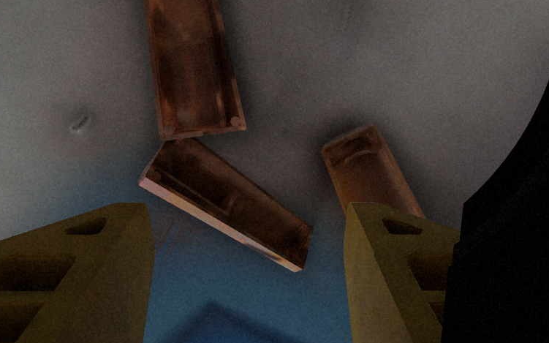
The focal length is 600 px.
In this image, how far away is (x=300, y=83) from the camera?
15.8 centimetres

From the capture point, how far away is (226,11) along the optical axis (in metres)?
0.152

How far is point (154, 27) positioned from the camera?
0.146m

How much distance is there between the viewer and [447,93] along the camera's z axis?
0.159m

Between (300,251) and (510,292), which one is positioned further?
(300,251)

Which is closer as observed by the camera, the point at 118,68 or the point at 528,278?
the point at 528,278

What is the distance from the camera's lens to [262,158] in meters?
0.163

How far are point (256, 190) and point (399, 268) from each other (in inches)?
3.43

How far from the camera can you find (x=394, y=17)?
15.3cm

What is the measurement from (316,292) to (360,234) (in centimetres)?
8.5

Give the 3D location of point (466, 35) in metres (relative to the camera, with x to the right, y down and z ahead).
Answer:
(0.049, -0.035, 0.154)

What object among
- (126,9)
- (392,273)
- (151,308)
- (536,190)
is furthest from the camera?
(151,308)

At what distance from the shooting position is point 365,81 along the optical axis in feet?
0.517

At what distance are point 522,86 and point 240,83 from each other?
0.074m

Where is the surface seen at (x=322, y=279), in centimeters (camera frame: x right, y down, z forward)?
(1.4, 3.1, 17.4)

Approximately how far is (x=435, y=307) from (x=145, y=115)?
107mm

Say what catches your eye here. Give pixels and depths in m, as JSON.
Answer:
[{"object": "casing", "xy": [284, 236], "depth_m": 0.168}]

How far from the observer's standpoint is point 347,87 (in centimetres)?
15.8
